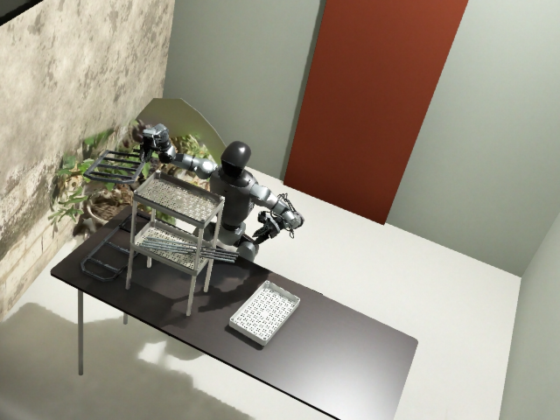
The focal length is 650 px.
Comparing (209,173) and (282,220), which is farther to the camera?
(209,173)

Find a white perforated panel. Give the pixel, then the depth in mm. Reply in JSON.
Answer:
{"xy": [245, 306], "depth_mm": 2788}

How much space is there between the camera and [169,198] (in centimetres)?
249.5

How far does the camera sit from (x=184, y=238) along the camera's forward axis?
8.909 ft

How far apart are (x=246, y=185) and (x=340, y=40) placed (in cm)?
160.4

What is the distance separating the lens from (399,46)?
3.920 metres

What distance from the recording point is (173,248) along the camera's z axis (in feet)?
8.602

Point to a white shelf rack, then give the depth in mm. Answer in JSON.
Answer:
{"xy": [183, 235], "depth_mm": 2714}

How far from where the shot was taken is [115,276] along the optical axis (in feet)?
9.134

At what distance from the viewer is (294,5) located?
4084 millimetres

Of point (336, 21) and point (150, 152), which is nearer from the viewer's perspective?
point (150, 152)

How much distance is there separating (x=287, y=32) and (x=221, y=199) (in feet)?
6.665

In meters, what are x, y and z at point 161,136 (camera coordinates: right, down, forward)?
(-0.480, -0.296, 2.632)

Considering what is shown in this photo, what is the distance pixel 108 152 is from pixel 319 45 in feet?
6.296

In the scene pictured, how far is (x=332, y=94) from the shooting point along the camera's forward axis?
167.74 inches

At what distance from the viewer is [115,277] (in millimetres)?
2779

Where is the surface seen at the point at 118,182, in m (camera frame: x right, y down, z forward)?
(-0.559, -0.095, 2.248)

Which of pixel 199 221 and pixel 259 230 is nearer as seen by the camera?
pixel 199 221

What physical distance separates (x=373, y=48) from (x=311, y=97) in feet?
1.828
